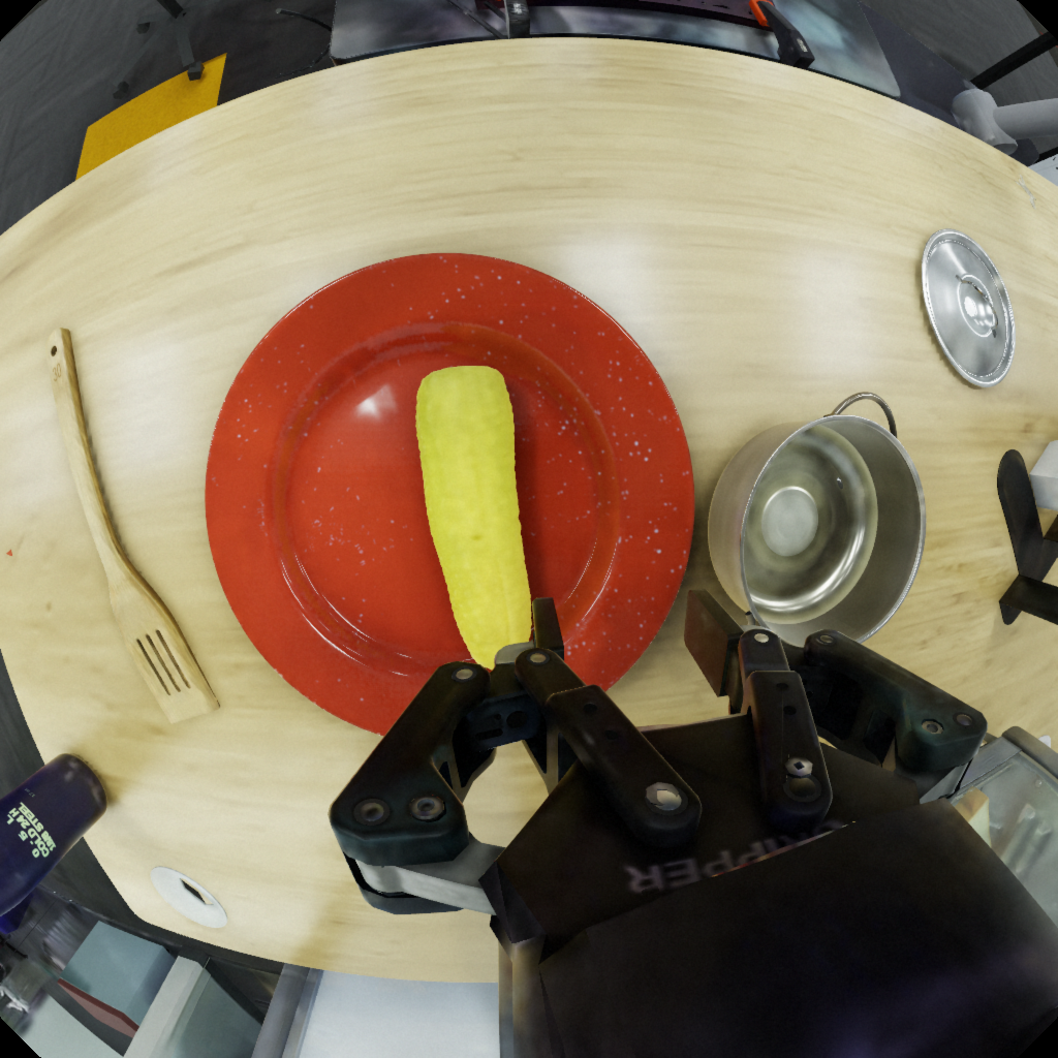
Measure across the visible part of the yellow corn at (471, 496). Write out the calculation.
Actual size ~ 14.1 cm
Opposite edges: (459, 366), (488, 668)
Size in the image = sqrt((488 - 459)**2 + (668 - 366)**2) = 303 px
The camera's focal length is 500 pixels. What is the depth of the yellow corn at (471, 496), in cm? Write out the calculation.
Distance from the camera = focal length * actual size / size in the image = 500 * 14.1 / 303 = 23.3 cm
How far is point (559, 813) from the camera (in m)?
0.075
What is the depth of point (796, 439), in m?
0.252
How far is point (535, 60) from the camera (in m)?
0.210
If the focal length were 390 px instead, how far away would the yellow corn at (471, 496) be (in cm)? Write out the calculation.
Distance from the camera = focal length * actual size / size in the image = 390 * 14.1 / 303 = 18.1 cm
